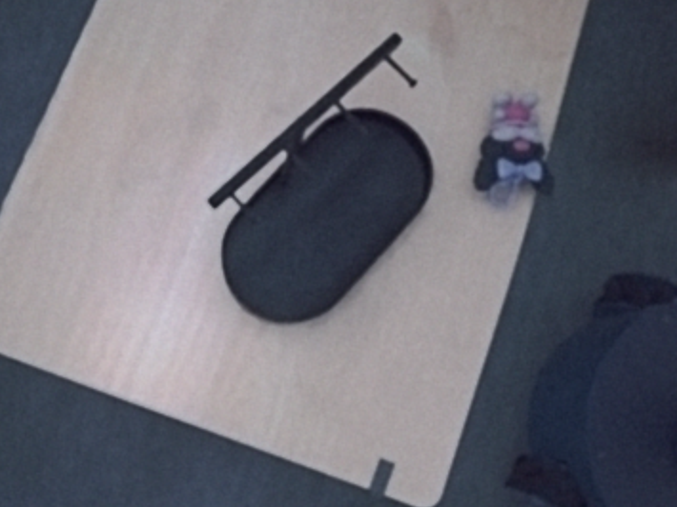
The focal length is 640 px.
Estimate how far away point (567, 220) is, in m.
1.474
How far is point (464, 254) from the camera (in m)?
0.785
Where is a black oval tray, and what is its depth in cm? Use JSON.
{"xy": [323, 178], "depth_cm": 78.8}
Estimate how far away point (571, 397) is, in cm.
119.2
